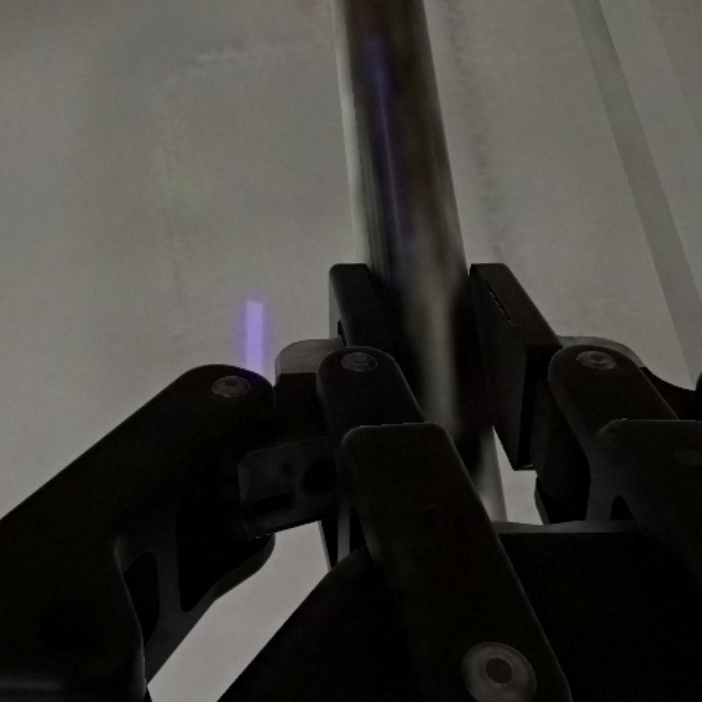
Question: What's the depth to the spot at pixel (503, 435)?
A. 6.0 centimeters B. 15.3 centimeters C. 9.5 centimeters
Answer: B

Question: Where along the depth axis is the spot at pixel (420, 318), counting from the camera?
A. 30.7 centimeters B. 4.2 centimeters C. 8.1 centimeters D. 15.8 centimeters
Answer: D

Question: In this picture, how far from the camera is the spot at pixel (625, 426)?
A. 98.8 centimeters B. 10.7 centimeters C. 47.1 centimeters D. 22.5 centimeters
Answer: B

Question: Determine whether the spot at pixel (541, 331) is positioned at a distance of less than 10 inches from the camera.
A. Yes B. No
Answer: A

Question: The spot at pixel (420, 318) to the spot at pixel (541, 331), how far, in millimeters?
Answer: 24 millimeters

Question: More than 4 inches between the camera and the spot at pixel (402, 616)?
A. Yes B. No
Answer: B

